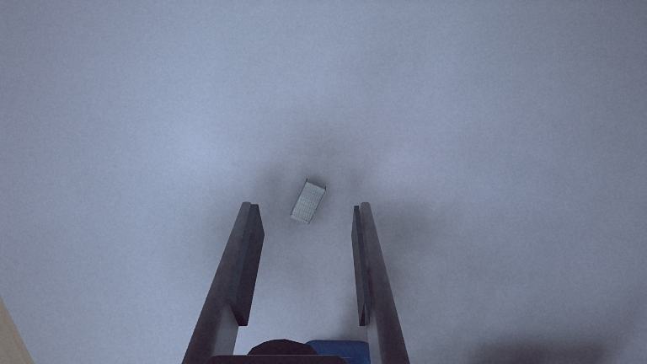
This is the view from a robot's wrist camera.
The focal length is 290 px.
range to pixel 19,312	0.196 meters
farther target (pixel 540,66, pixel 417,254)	pixel 417,254
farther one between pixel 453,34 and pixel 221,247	pixel 221,247
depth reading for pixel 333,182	0.166 meters
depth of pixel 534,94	0.151 meters
